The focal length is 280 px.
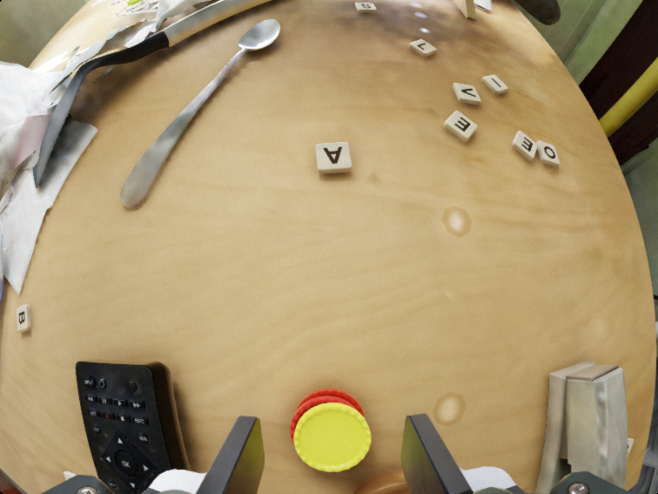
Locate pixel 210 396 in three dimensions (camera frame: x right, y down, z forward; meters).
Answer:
(-0.058, 0.073, 0.116)

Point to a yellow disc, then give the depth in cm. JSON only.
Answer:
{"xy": [338, 449], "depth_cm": 9.7}

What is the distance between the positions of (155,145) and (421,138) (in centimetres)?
17.2

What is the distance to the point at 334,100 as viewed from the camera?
169 mm

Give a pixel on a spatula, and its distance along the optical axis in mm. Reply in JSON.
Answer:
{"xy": [136, 51], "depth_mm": 167}

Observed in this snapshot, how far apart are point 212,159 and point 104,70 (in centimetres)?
22.9

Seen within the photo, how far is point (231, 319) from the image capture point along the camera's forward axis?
128 millimetres

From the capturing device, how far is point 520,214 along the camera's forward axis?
5.78 inches

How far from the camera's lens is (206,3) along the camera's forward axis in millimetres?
206

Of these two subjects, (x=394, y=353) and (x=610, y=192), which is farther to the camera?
(x=610, y=192)

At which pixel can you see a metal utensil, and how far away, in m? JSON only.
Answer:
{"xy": [158, 148], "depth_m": 0.153}

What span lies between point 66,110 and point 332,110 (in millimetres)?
221

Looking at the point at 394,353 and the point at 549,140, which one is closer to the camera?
the point at 394,353

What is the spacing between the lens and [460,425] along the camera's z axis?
4.43 inches

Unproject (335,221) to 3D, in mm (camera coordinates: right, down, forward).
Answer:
(3, -13, 143)

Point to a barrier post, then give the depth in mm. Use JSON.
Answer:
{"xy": [619, 110], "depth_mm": 448}

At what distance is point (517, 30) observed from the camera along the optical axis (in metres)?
0.225

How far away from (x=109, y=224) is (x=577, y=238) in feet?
1.027

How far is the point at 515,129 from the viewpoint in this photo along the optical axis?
16.8cm

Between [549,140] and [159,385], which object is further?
[549,140]

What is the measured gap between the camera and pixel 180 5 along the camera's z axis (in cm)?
16.8
